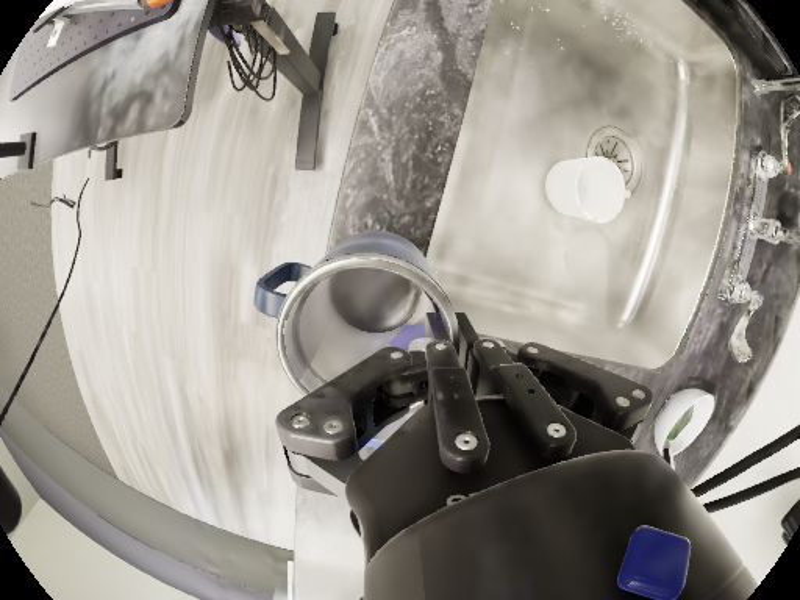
Operator: How far ahead, along the approach direction, is the white bowl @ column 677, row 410 from the gripper fingers?
Robot: 0.062 m
Operator: How far ahead, along the approach direction, is the white cup from the gripper fingers?
Robot: 0.242 m
Operator: How far ahead, along the approach direction, is the cold water lever @ column 736, row 344 from the gripper fingers?
Robot: 0.025 m
Operator: Could you tell me the side and height adjustment to line the gripper up with the white cup?
Robot: 0.248 m right, 0.089 m up
